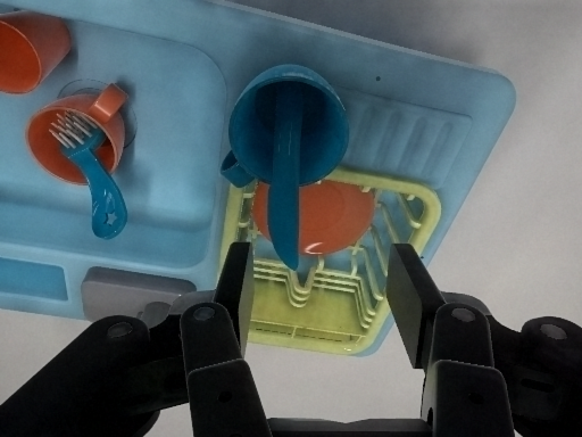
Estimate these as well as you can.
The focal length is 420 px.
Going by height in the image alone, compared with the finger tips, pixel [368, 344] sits lower.
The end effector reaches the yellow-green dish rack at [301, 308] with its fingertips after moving 1 millimetre left, 144 millimetres down and 170 millimetres forward.
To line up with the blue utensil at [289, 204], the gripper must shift left.
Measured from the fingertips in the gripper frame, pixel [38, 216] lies 212 millimetres left, 60 millimetres down and 177 millimetres forward.
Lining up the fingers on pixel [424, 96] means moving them 65 millimetres right and 41 millimetres up.
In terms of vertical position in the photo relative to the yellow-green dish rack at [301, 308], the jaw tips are further up.
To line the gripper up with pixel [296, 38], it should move 7 millimetres left and 71 millimetres up.
